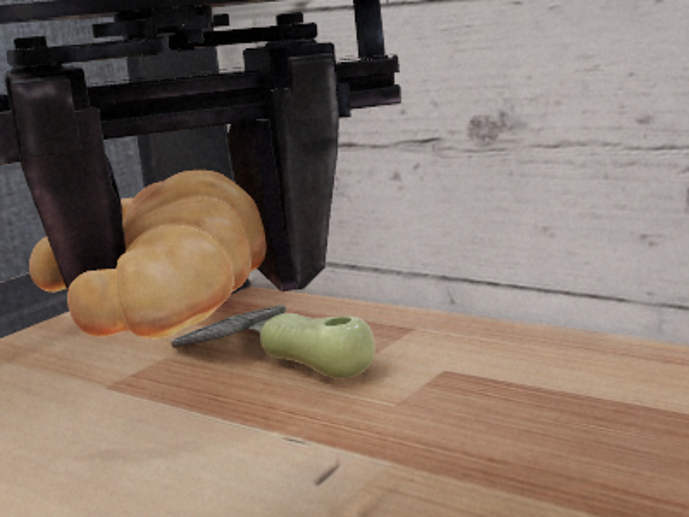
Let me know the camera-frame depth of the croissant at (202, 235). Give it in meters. About 0.187 m.
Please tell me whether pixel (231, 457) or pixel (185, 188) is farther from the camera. Pixel (231, 457) is further.
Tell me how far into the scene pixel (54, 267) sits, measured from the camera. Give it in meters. Approximately 0.215 m.
